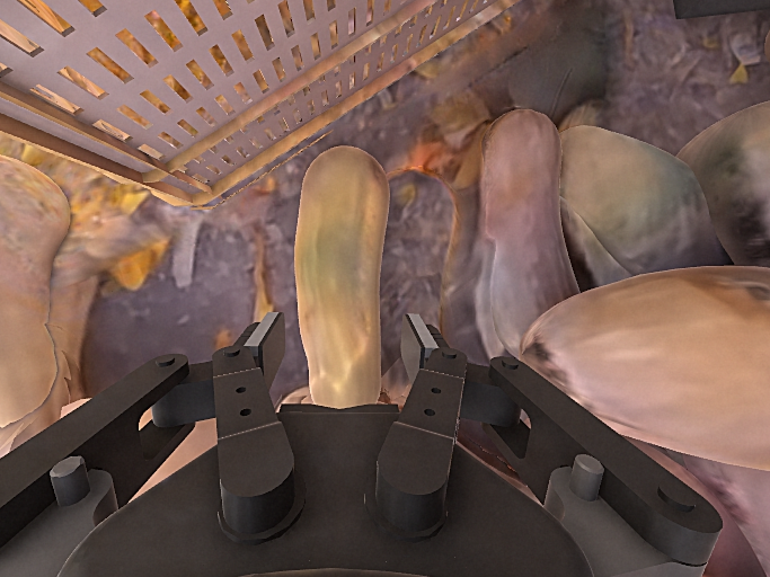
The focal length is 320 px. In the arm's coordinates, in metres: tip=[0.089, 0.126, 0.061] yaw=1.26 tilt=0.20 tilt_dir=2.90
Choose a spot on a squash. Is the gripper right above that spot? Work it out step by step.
Squash: pixel (335, 299)
Spot straight below the gripper: (347, 298)
Offset right in the image ≈ -0.010 m
Offset up in the image ≈ 0.000 m
Image right, in the arm's axes = (cos(yaw), sin(yaw)) = (cos(1.26), sin(1.26)) = (0.306, 0.952)
Image up, in the arm's axes = (-sin(yaw), cos(yaw)) = (-0.952, 0.306)
Move = offset right · image right + offset up · image up = -0.010 · (0.306, 0.952) + 0.000 · (-0.952, 0.306) = (-0.003, -0.010) m
Goal = tip + move = (0.089, 0.126) + (-0.003, -0.010) = (0.086, 0.116) m
Length of the move = √((-0.003)² + (-0.010)²) = 0.010 m
Lined up (within 0.02 m)? 0.010 < 0.02, so yes
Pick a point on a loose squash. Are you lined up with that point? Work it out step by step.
Loose squash: pixel (530, 202)
Spot straight below the gripper: (347, 298)
Offset right in the image ≈ 0.175 m
Offset up in the image ≈ 0.094 m
Image right, in the arm's axes = (cos(yaw), sin(yaw)) = (cos(1.26), sin(1.26)) = (0.306, 0.952)
Image up, in the arm's axes = (-sin(yaw), cos(yaw)) = (-0.952, 0.306)
Move = offset right · image right + offset up · image up = 0.175 · (0.306, 0.952) + 0.094 · (-0.952, 0.306) = (-0.036, 0.195) m
Goal = tip + move = (0.089, 0.126) + (-0.036, 0.195) = (0.053, 0.321) m
Length of the move = √((-0.036)² + 0.195²) = 0.198 m
Lined up (within 0.02 m)? 0.198 ≥ 0.02, so no
